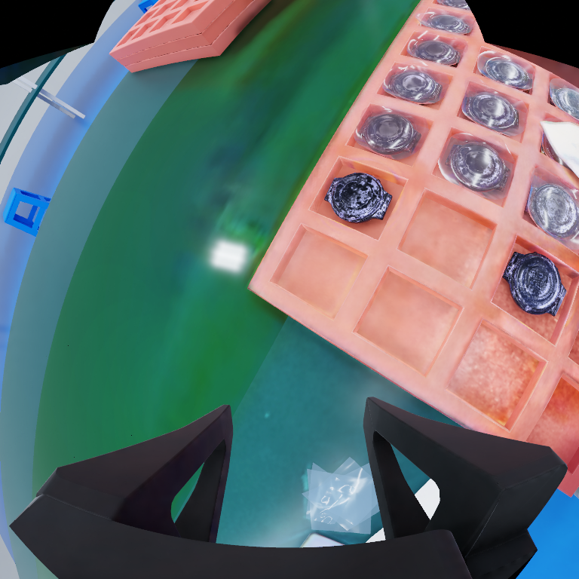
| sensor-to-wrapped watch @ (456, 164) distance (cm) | 21 |
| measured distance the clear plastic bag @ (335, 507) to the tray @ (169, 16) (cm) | 80 |
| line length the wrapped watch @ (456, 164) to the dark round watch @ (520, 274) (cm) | 10 |
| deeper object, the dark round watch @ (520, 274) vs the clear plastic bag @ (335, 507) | clear plastic bag |
